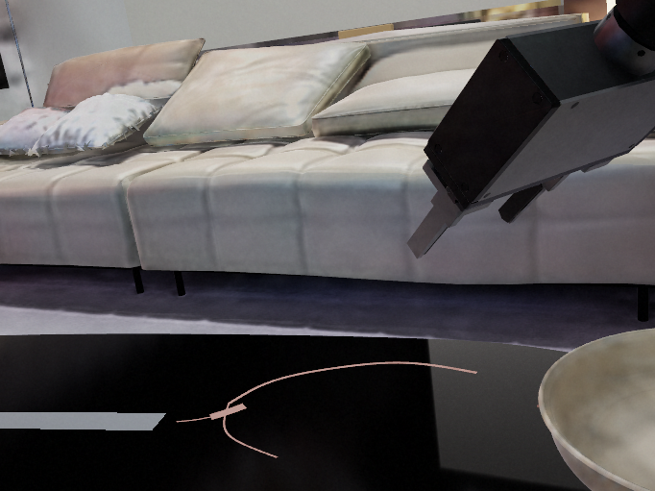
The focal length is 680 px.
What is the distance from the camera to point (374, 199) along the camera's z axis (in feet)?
5.13

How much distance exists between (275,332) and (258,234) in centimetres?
26.4

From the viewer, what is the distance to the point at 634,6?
1.032 ft

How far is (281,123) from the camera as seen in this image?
2.16 meters

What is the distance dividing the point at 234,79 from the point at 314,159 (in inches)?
27.67

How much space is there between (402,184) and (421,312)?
0.31 meters

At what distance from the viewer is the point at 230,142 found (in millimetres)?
2398

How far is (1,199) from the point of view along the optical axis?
6.905 feet

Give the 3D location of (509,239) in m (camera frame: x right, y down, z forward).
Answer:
(0.390, -0.012, 1.451)

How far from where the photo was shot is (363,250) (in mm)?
1616

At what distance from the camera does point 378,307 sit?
166.6cm

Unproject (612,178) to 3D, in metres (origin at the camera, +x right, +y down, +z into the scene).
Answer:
(0.547, -0.129, 1.301)

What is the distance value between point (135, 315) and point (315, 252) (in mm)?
549

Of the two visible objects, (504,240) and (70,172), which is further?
(70,172)

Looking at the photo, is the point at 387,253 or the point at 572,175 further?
the point at 387,253

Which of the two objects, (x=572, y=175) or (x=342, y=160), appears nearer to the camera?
(x=572, y=175)

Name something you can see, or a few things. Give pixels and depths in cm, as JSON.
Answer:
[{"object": "white pillow", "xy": [100, 138], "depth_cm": 223.8}, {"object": "cushion", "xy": [208, 114], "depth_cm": 228.9}]

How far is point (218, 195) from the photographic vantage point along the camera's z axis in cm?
173.8
